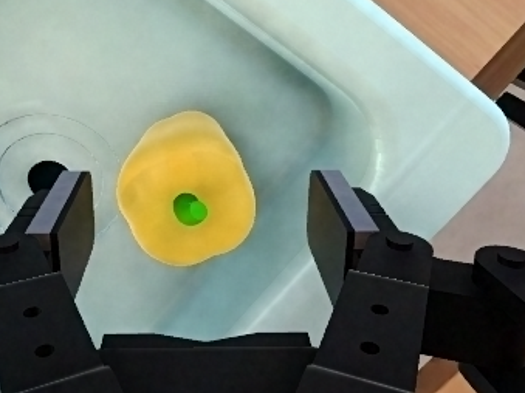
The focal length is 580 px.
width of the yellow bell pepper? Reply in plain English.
Something like 4.0 centimeters.
